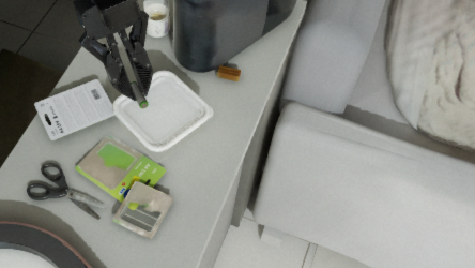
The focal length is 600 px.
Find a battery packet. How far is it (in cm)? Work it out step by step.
Location: (67, 112)
Edges: (42, 122), (107, 96)
Size in pixels = √((107 - 42)² + (122 - 96)²) = 70 px
True size ≈ 11.5 cm
Depth = focal length · true size / size in pixels = 600 · 11.5 / 70 = 98.6 cm
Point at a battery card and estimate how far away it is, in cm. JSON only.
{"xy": [116, 166], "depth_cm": 94.6}
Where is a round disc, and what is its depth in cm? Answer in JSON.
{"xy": [1, 261], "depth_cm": 85.2}
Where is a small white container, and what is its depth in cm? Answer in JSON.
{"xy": [156, 28], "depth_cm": 108.2}
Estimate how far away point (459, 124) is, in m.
1.58
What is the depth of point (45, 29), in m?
2.52
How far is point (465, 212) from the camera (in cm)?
147.2
